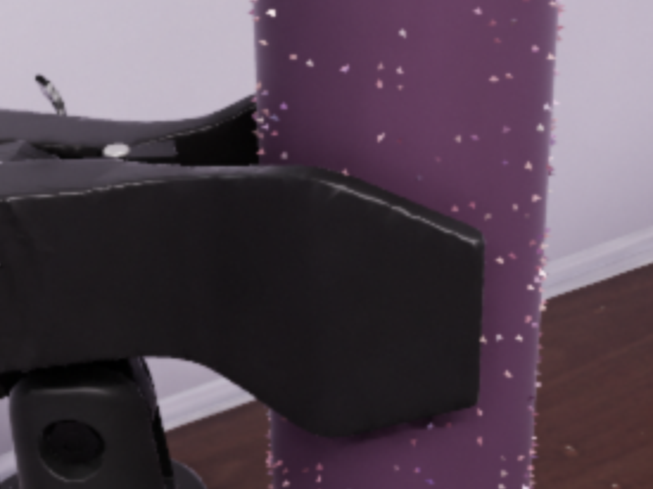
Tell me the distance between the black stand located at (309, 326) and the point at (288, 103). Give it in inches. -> About 1.1 inches.
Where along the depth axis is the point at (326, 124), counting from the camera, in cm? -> About 16.8 centimetres.
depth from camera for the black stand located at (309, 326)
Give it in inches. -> About 6.9 inches.
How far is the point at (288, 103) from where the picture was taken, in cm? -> About 17.1 centimetres.
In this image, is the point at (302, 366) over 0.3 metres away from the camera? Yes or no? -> No.
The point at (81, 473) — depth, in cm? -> About 20.1 centimetres.
